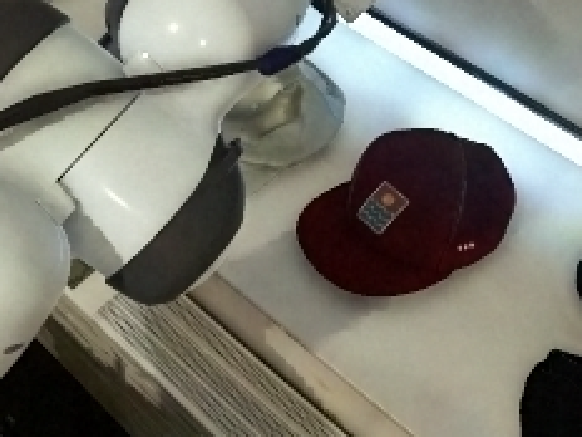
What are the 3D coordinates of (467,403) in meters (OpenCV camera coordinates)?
(0.186, 0.195, 0.999)

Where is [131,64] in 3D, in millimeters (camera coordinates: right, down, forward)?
(-97, -93, 518)

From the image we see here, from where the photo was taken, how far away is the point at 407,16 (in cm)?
124.0

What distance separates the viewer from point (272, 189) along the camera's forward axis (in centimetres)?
115.6

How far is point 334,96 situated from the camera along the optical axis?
1.243 meters

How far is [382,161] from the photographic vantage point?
1.094 metres

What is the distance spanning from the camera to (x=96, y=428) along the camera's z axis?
1787 mm

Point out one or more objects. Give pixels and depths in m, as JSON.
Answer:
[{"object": "red hat", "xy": [375, 214], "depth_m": 1.073}]

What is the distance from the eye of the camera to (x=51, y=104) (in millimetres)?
471

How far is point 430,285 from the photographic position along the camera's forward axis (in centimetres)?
105.2

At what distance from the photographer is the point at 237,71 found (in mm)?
520
